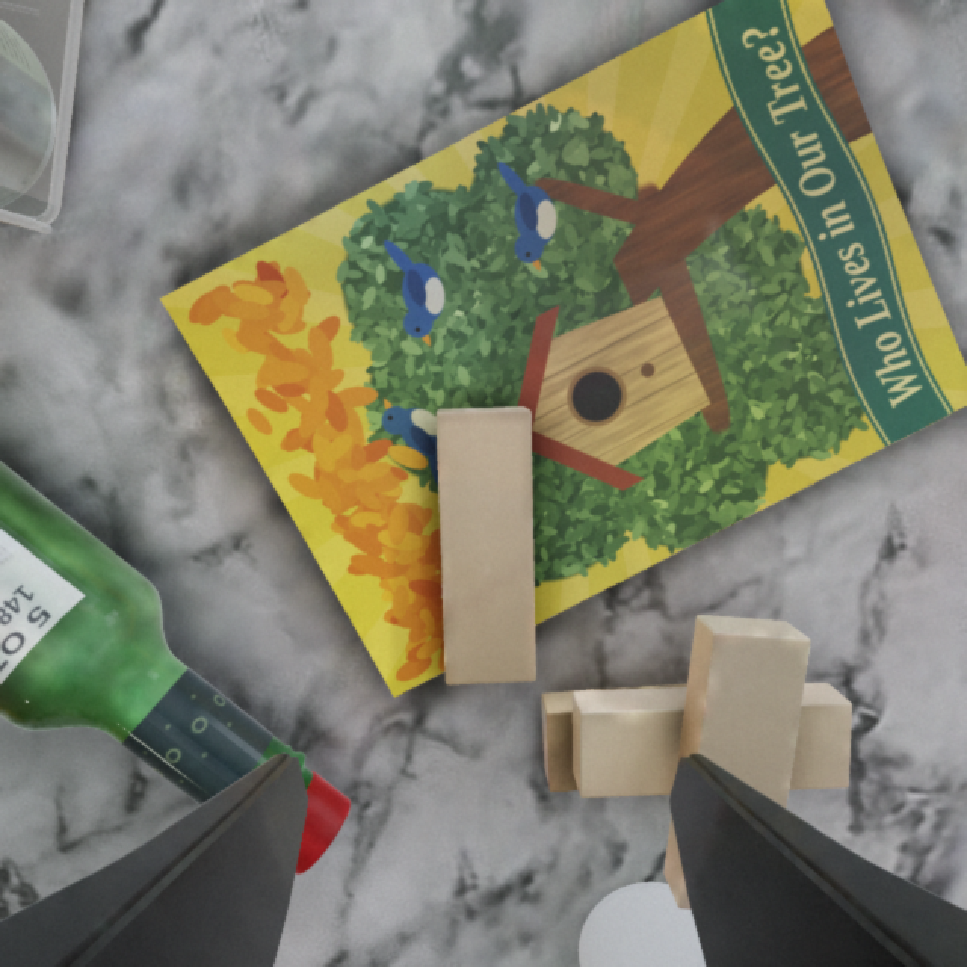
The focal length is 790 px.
Prompt: I need the approach-axis distance from the fingertips to the yellow book at (624, 280). Answer in a sentence.
Response: Along the tool axis, the yellow book at (624, 280) sits beyond the tool tip by 14.6 cm.

Prompt: Is the yellow book at (624, 280) on the left or right of the gripper as seen in the photo? Answer in a sentence.
Response: From the hand's current position, the yellow book at (624, 280) is to the right.

Prompt: For alignment with the wooden block at (500, 612), what lateral step should the arm take? Answer in a sentence.
Response: The arm's lateral step to align the jaws with the wooden block at (500, 612) is 0.4 cm right.

Prompt: From fingertips to the point at (135, 650), what's the distance? Answer in a sentence.
Response: The gap between the jaw tips and the point at (135, 650) is about 13.0 cm.

Prompt: The point at (526, 946) on the left side of the tool?
Response: no

